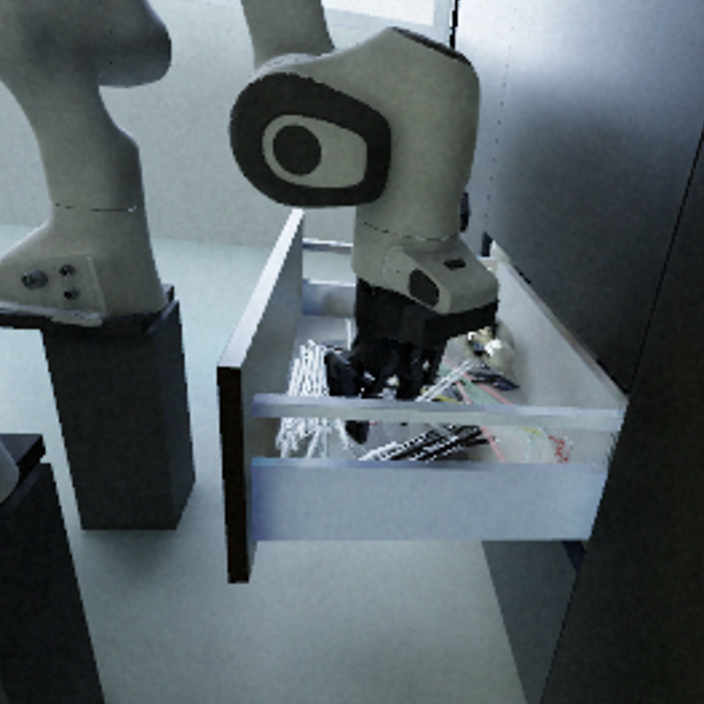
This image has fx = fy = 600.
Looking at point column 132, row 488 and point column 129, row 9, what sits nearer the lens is point column 129, row 9.
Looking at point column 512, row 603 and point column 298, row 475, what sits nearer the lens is point column 298, row 475.
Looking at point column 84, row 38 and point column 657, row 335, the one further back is point column 84, row 38.
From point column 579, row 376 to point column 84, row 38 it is 66.2 cm.
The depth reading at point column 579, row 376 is 58.0 cm.
